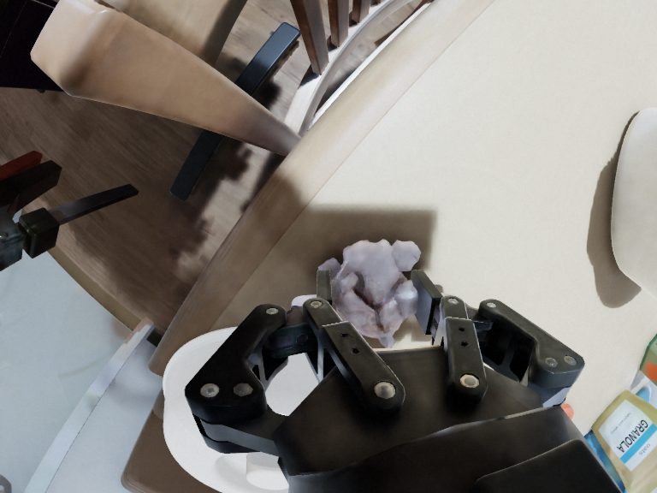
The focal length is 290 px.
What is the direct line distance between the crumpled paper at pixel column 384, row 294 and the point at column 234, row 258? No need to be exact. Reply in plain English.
About 9 cm, straight-line.
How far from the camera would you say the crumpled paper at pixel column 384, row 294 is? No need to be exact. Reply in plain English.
The crumpled paper at pixel column 384, row 294 sits about 15 cm away.
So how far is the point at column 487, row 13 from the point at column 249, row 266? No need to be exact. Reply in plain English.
Somewhere around 22 cm.
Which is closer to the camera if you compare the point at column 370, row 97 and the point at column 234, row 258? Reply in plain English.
The point at column 370, row 97 is the nearer one.
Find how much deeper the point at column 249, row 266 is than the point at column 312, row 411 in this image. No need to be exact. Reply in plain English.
Just about 10 cm.
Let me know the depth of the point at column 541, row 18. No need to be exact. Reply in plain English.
Its depth is about 12 cm.
